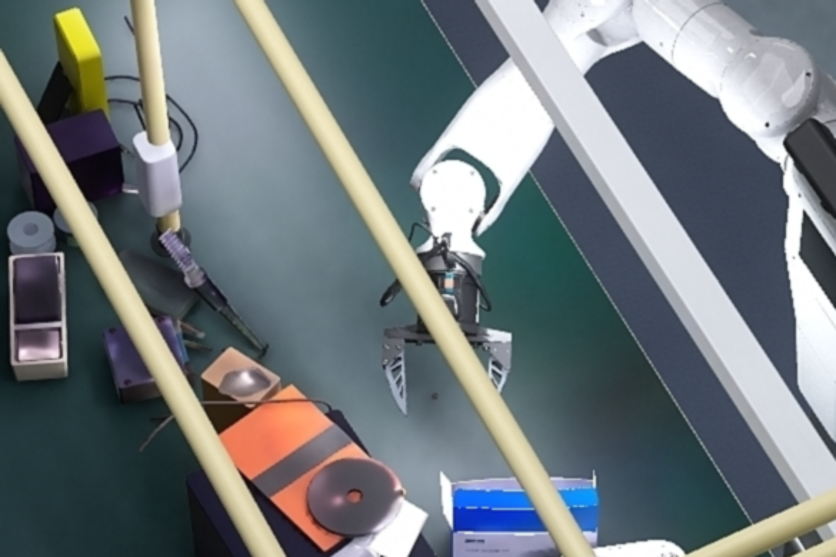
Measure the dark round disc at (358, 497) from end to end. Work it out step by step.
True span ≈ 11.2 cm
Edge pixels: (305, 497), (402, 497)
Span in pixels = 402 - 305 = 97 px
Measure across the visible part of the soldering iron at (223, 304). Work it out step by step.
True span ≈ 12.4 cm
Edge pixels: (185, 267), (257, 338)
Span in pixels = √((257 - 185)² + (338 - 267)²) = 101 px
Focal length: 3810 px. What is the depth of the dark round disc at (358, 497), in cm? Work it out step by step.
Depth = focal length × true span / span in pixels = 3810 × 11.2 / 97 = 439.9 cm
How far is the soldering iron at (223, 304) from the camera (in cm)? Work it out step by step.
Depth = focal length × true span / span in pixels = 3810 × 12.4 / 101 = 467.8 cm
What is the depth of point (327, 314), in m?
4.761
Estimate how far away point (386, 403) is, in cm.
468.2
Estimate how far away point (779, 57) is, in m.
4.262
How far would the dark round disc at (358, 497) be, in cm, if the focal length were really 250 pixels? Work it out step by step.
Depth = focal length × true span / span in pixels = 250 × 11.2 / 97 = 28.9 cm
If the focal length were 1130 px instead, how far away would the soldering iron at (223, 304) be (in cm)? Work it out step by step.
Depth = focal length × true span / span in pixels = 1130 × 12.4 / 101 = 138.7 cm
